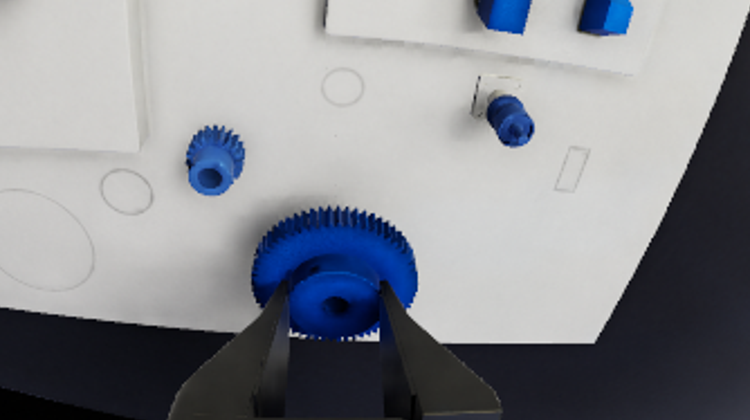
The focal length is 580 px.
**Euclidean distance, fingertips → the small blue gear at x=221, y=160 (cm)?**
About 6.4 centimeters straight-line.

